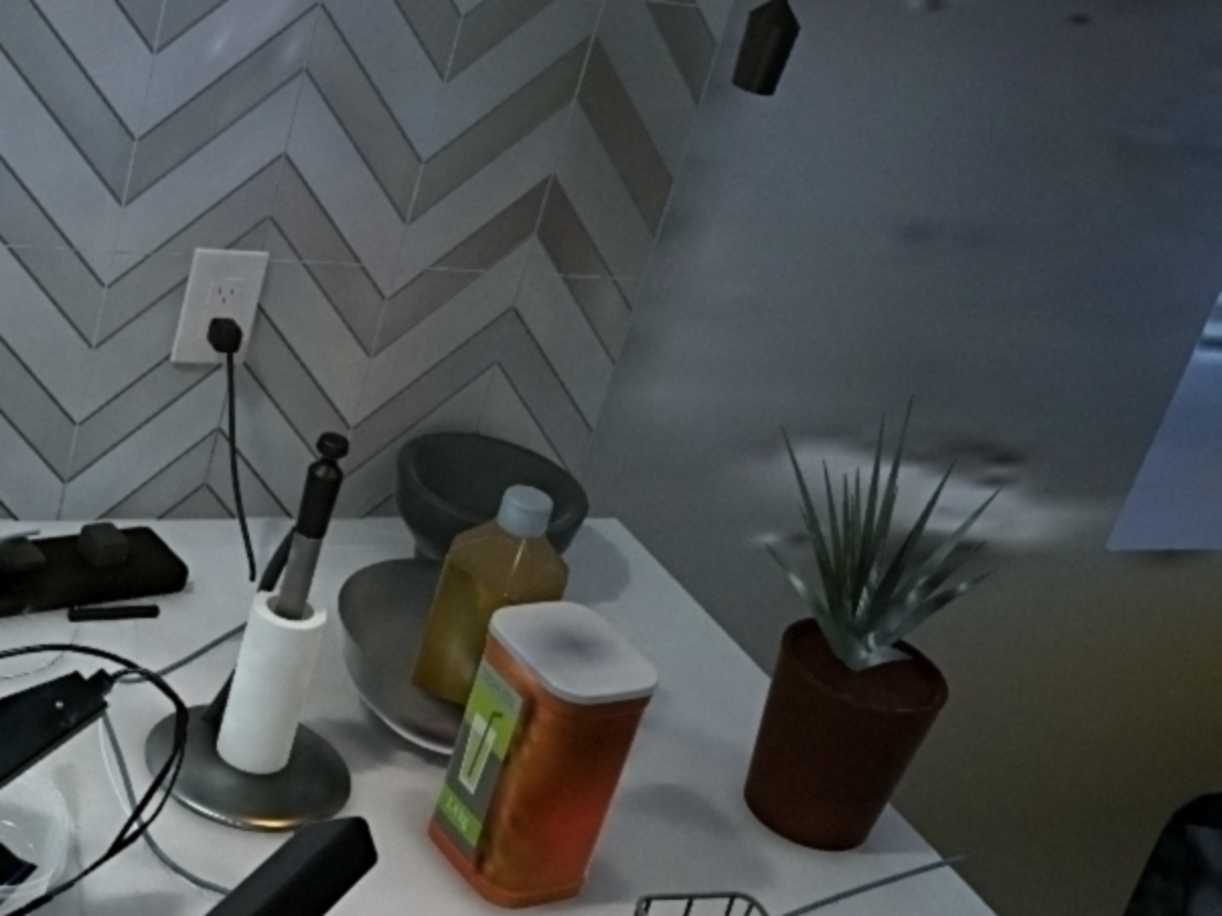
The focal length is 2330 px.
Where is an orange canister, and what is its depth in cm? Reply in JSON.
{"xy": [536, 726], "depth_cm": 187.2}
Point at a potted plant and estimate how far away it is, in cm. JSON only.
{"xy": [825, 702], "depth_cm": 206.4}
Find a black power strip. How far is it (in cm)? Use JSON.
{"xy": [134, 570], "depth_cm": 220.6}
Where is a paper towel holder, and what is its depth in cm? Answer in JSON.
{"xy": [246, 775], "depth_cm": 198.7}
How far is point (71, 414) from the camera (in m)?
2.249
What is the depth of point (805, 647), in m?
2.143
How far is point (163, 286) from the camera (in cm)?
221.6
